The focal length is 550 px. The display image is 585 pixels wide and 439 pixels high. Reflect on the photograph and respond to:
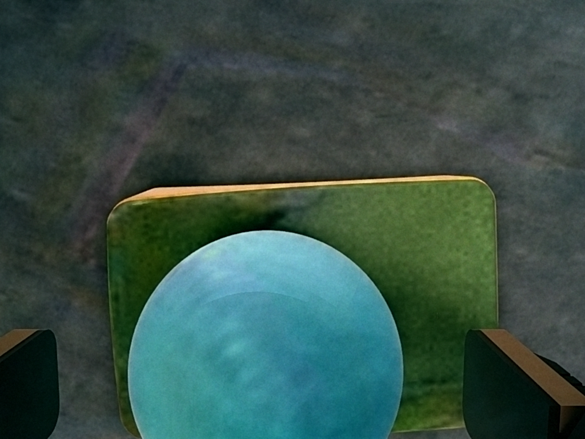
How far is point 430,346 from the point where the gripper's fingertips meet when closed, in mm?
56

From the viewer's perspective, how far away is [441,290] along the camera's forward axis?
15.1 cm

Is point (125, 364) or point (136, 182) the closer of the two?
point (125, 364)

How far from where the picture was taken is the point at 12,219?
7.25 inches

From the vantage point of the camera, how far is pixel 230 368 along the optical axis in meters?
0.10

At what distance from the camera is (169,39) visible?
0.581 ft

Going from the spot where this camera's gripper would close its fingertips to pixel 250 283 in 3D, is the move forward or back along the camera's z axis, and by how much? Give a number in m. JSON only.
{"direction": "back", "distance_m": 0.017}

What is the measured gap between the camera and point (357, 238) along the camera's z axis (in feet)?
0.49

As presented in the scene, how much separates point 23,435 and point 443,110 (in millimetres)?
146

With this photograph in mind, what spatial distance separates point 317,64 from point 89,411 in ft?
0.46

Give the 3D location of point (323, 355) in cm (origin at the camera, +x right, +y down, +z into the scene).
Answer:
(0.6, 2.4, 9.9)

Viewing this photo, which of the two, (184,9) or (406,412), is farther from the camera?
(184,9)

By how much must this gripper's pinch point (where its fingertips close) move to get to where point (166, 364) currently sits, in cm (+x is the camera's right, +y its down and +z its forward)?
(-1.7, -0.5, -1.9)

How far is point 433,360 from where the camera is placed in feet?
0.50

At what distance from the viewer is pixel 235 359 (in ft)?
0.32

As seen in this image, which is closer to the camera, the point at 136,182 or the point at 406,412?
the point at 406,412

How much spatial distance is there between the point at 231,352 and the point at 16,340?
42mm

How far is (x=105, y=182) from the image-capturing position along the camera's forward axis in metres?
0.18

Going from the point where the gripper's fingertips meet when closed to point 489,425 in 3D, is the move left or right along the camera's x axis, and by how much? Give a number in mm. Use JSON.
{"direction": "right", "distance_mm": 43}

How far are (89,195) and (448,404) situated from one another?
5.13 inches

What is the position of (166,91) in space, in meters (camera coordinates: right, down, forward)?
(-0.041, -0.042, 0.179)

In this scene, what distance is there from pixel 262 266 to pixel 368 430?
3.7 cm

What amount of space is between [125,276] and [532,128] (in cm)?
13.5

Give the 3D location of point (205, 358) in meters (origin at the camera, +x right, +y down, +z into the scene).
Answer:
(-0.016, 0.025, 0.098)

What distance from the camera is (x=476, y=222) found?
15.0cm
